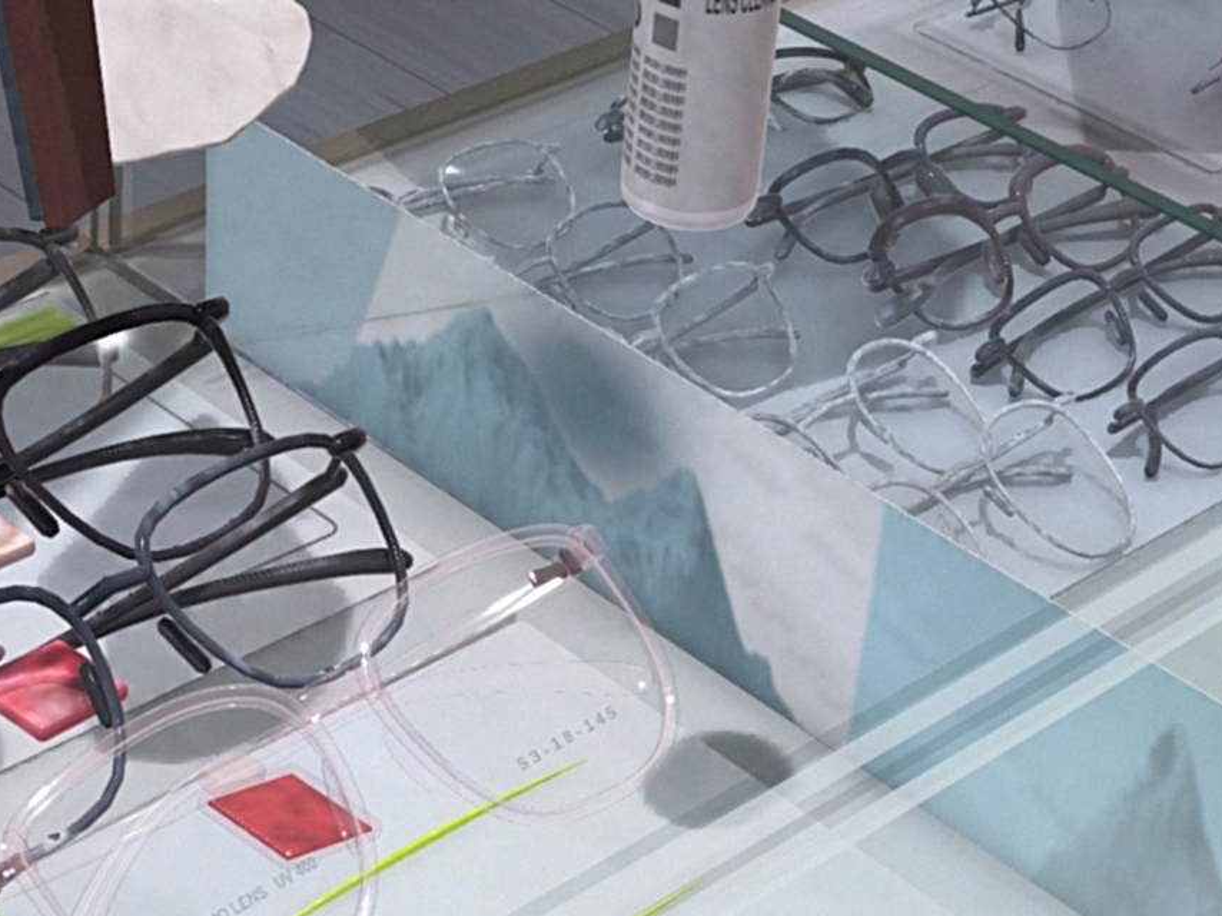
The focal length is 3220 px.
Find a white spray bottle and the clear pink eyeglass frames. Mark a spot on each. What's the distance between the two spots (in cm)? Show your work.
White spray bottle: at (694, 122), depth ≈ 73.3 cm
Clear pink eyeglass frames: at (255, 799), depth ≈ 54.1 cm
Offset in the image plane ≈ 17.0 cm
Depth offset = 73.3 - 54.1 = 19.2 cm
Straight-line distance = √(offset in the image plane² + depth offset²) = √(17.0² + 19.2²) = 25.6 cm
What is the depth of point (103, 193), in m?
0.59
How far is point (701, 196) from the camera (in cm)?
74.4
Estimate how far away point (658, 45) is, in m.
0.73
